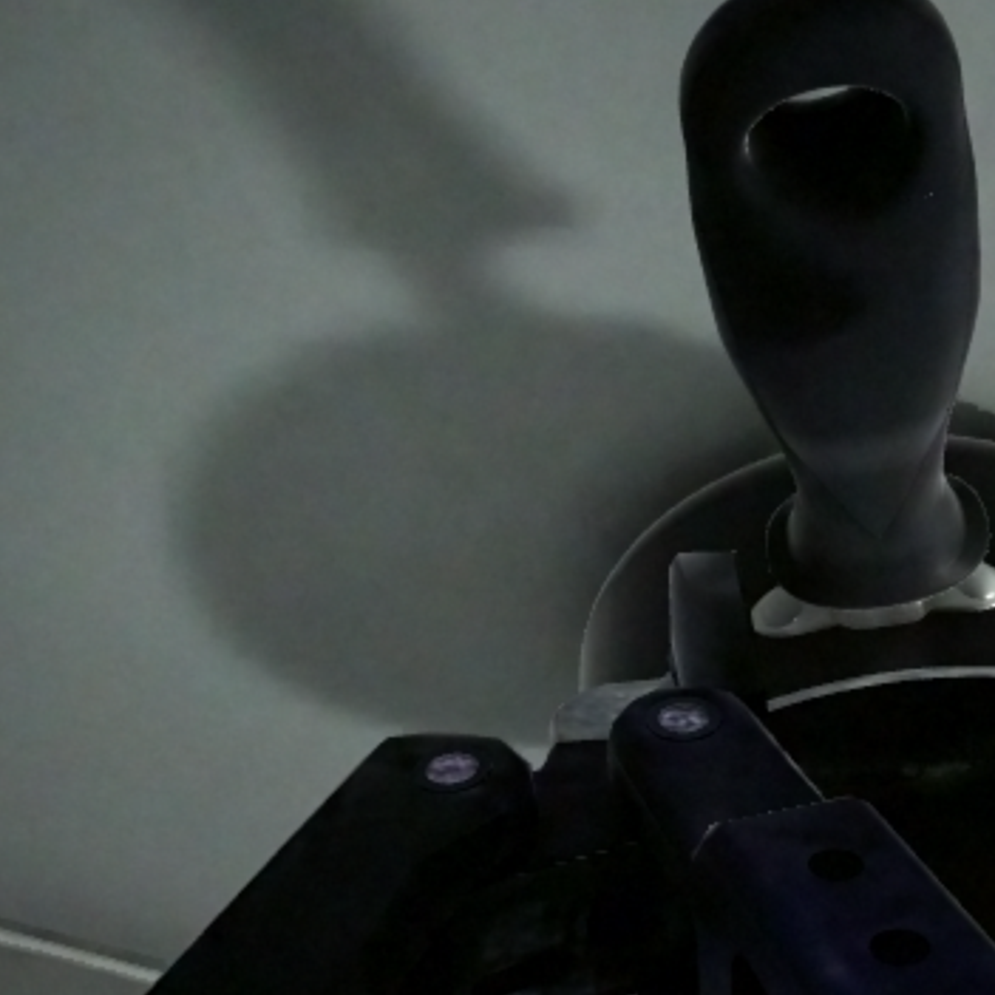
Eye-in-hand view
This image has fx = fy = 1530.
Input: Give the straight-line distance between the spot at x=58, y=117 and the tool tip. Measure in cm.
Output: 18.6 cm.
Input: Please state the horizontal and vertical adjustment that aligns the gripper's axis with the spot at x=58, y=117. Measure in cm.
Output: 13.3 cm to the left / 4.3 cm up.
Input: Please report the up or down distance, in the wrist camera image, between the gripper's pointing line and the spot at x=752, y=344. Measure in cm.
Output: 2.6 cm up.
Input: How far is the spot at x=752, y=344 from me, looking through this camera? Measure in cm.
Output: 18.6 cm.
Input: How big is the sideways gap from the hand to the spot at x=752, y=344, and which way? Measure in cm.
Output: 1.9 cm to the left.
